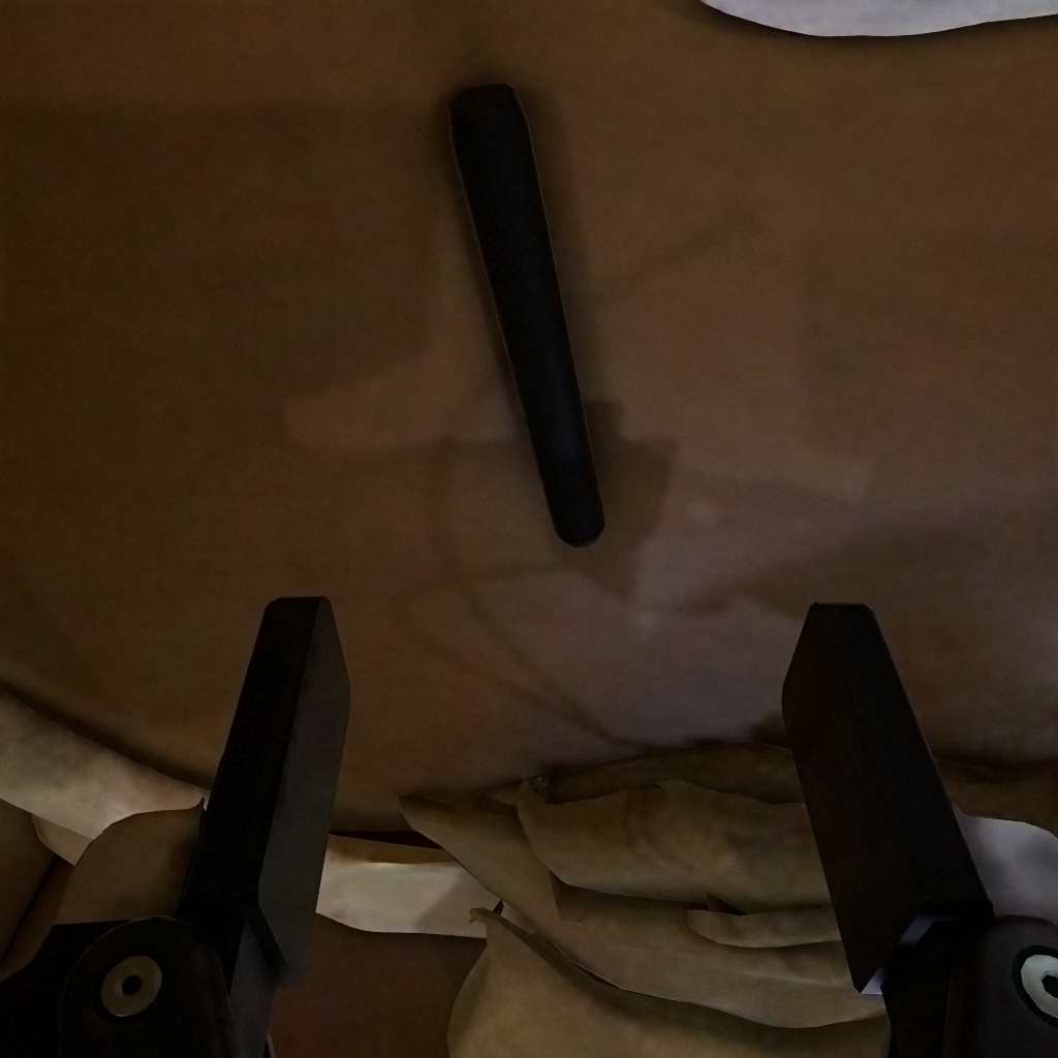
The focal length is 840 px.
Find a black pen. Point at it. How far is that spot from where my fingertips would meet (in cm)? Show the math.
Where the fingertips would meet: pixel (564, 622), depth ≈ 11.1 cm
Black pen: pixel (526, 245), depth ≈ 12.2 cm
Forward = object depth - fingertip depth = 12.2 - 11.1 = 1.1 cm
Right of the fingertips ≈ -0.5 cm
Down from the fingertips ≈ -5.3 cm
Straight-line distance = √(forward² + right² + down²) = √(1.1² + (-0.5)² + (-5.3)²) = 5.4 cm
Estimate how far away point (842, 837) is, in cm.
9.2
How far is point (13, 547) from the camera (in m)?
0.203
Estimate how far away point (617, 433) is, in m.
0.167
